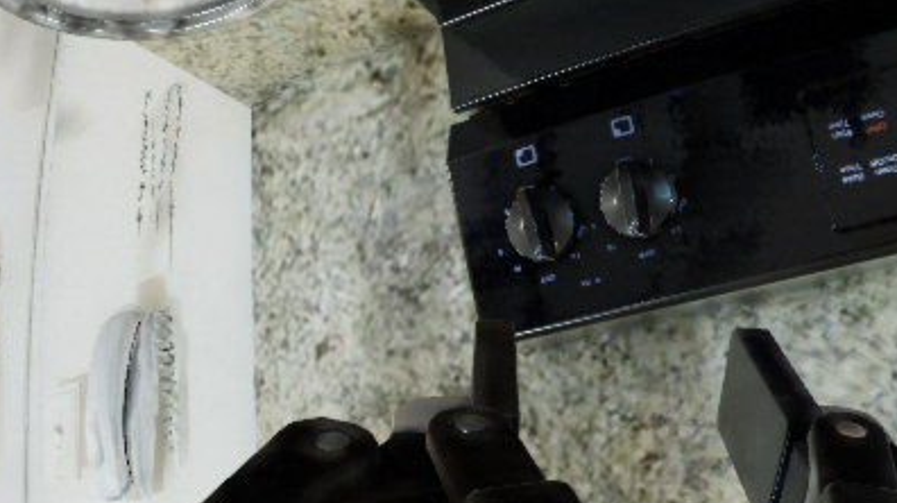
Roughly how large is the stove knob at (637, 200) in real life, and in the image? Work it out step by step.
Actual span ≈ 5.0 cm
Edge pixels: (621, 233), (655, 165)
Apparent span = sqrt((655 - 621)^2 + (233 - 165)^2) = 76 px
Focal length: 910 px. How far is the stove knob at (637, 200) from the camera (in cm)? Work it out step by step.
Depth = focal length * actual span / apparent span = 910 * 5.0 / 76 = 59.9 cm
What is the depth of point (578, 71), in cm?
65.3
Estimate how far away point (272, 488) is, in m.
0.11
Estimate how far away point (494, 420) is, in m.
0.12
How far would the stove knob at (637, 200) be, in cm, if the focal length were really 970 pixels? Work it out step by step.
Depth = focal length * actual span / apparent span = 970 * 5.0 / 76 = 63.8 cm
